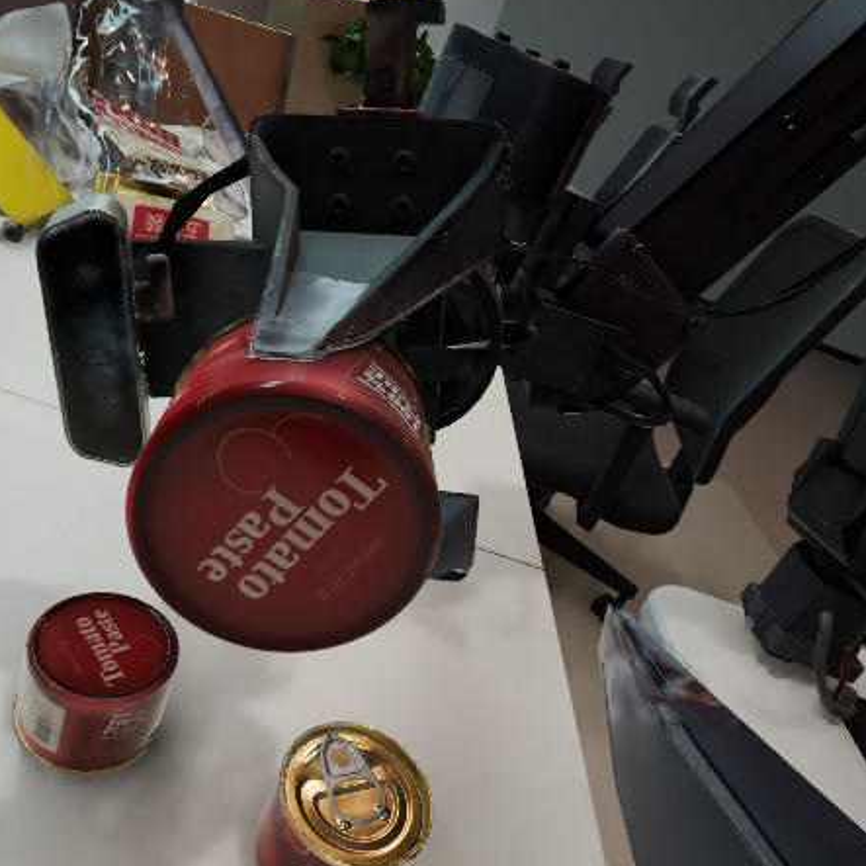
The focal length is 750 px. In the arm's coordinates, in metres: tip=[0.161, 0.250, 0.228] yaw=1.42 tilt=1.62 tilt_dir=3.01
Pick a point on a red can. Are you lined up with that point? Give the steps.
Red can: pixel (321, 548)
Going straight down, the gripper lands: below the image
Offset right in the image ~ 0.003 m
Offset up in the image ~ 0.020 m
Image right, in the arm's axes = (cos(yaw), sin(yaw)) = (cos(1.42), sin(1.42)) = (0.150, 0.989)
Image up, in the arm's axes = (-sin(yaw), cos(yaw)) = (-0.989, 0.150)
Move = offset right * image right + offset up * image up = 0.003 * (0.150, 0.989) + 0.020 * (-0.989, 0.150) = (-0.019, 0.006) m
Target = tip + move = (0.161, 0.250) + (-0.019, 0.006) = (0.142, 0.256) m
Length of the move = sqrt((-0.019)**2 + 0.006**2) = 0.01992 m
Lined up (within 0.02 m)? 0.01992 < 0.02, so yes
